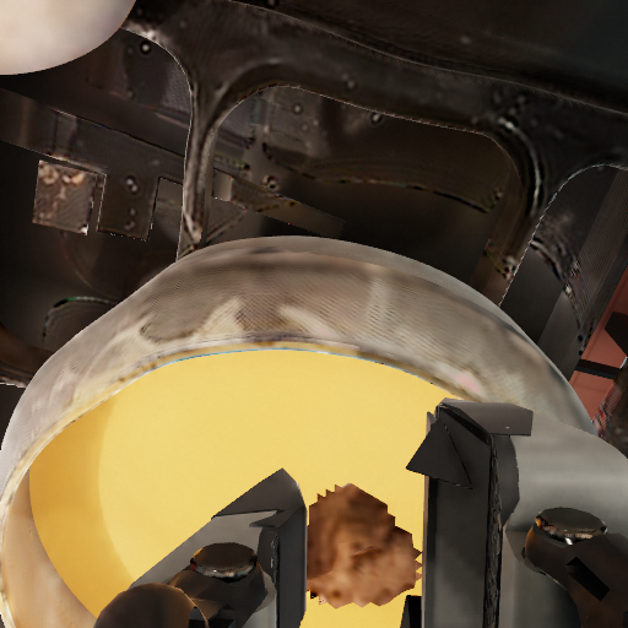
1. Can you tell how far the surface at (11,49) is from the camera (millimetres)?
177 mm
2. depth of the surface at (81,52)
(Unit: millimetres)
191 mm
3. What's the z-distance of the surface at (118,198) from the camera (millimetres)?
287 mm
